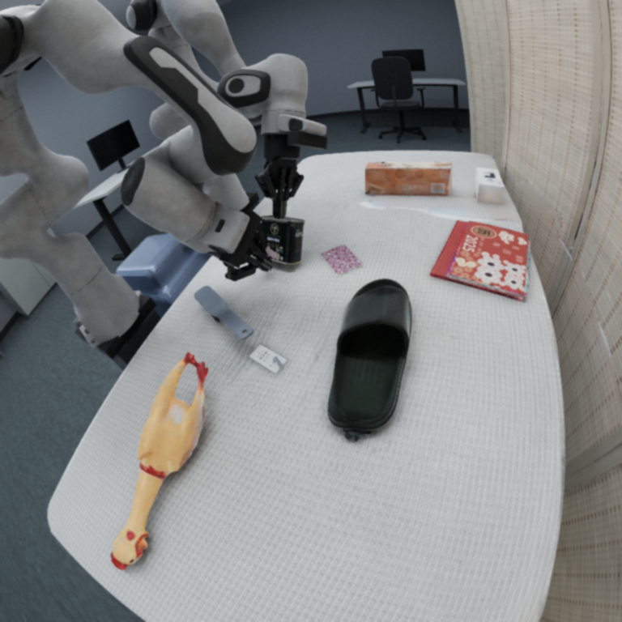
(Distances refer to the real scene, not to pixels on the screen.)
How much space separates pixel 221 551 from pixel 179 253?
0.772 meters

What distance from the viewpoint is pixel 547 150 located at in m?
0.585

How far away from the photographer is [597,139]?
1.232 ft

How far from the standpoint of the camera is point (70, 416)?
1.385 m

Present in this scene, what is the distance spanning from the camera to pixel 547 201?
657 mm

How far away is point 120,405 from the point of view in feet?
1.568

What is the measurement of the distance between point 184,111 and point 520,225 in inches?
28.81

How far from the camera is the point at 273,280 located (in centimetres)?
63.1

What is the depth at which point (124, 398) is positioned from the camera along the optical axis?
1.598 feet

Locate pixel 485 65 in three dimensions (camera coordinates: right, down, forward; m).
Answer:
(0.902, -1.270, 1.029)

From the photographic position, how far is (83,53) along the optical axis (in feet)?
0.666

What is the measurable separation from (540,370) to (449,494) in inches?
9.10

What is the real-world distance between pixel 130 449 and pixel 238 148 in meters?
0.493

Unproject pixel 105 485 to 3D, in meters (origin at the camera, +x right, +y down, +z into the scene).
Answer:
(-0.338, 0.287, 0.365)

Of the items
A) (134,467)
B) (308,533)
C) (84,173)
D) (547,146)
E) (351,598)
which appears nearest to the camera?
(351,598)

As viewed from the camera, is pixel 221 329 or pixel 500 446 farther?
pixel 221 329

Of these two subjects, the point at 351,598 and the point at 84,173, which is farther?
the point at 84,173
